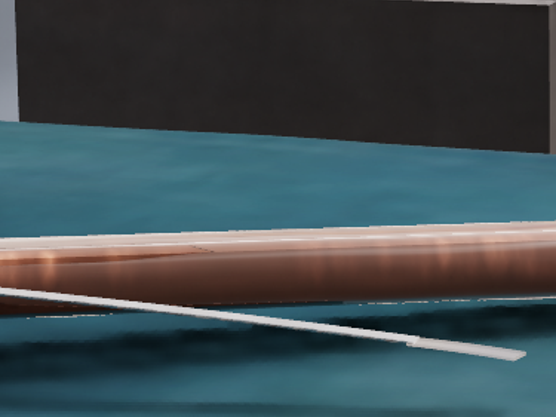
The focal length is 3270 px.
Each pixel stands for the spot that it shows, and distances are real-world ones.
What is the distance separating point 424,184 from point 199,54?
0.895ft

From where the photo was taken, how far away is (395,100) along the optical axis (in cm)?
78.4

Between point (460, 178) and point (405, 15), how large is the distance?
9.58 inches

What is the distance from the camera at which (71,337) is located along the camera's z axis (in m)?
0.433

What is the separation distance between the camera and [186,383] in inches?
16.03

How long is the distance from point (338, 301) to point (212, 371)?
0.068 ft

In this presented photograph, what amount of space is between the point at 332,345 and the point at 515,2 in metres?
0.355

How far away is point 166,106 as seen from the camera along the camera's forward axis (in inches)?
31.80

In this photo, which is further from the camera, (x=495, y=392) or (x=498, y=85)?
(x=498, y=85)

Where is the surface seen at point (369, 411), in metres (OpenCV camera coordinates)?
(0.011, 0.024, 0.392)

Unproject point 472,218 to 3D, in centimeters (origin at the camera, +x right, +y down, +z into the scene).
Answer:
(3.0, 0.2, 50.6)

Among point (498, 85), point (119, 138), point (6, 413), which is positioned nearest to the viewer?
point (6, 413)

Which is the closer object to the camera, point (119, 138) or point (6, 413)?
point (6, 413)

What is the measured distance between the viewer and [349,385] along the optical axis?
1.327 ft

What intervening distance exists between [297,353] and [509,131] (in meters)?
0.359

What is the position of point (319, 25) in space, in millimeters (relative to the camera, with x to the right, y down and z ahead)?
(10, -44, 788)

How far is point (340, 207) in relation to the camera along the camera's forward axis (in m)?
0.517

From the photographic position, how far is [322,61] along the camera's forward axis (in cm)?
78.9

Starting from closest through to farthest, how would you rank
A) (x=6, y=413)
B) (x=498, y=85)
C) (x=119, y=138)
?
(x=6, y=413) < (x=119, y=138) < (x=498, y=85)

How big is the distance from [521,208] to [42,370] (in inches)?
4.76

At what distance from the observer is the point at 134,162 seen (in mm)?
560

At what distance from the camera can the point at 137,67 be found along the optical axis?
0.809m
